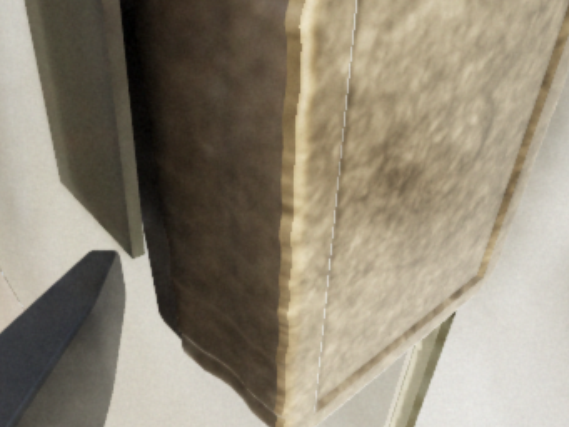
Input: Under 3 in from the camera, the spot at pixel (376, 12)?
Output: Yes
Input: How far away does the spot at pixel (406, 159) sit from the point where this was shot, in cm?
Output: 7 cm
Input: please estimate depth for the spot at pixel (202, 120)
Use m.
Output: 0.06 m
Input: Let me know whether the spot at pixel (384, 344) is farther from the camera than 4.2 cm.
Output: Yes
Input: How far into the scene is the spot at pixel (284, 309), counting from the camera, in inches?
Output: 3 in
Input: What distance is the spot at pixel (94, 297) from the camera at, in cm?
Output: 8 cm
